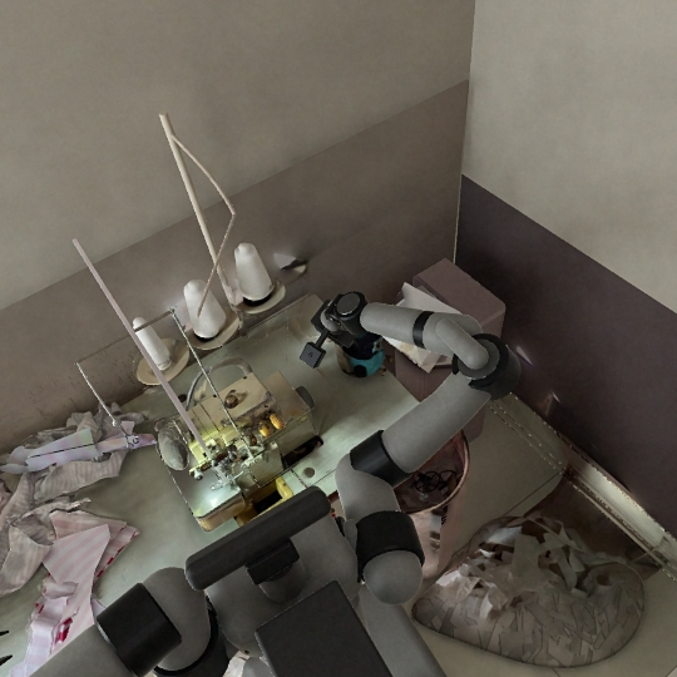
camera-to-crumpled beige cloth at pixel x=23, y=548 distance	120 cm
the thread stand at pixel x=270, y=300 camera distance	142 cm
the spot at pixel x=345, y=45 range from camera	124 cm
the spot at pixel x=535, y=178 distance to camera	148 cm
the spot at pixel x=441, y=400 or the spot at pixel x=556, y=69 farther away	the spot at pixel x=556, y=69
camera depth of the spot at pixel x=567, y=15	119 cm
